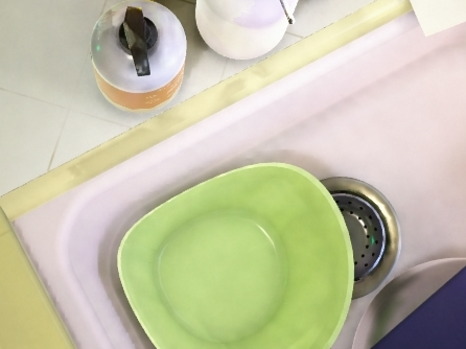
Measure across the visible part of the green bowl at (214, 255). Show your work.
True size ≈ 20.0 cm
Opposite edges: (117, 255), (353, 255)
Size in pixels = 353 - 117 = 236 px
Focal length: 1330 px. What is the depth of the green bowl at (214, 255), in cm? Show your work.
Distance = focal length × true size / size in pixels = 1330 × 20.0 / 236 = 112.7 cm
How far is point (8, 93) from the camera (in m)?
1.024
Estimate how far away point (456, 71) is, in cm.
127.6
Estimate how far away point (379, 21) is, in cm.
109.8
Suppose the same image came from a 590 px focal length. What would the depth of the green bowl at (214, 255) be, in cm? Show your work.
Distance = focal length × true size / size in pixels = 590 × 20.0 / 236 = 50.0 cm
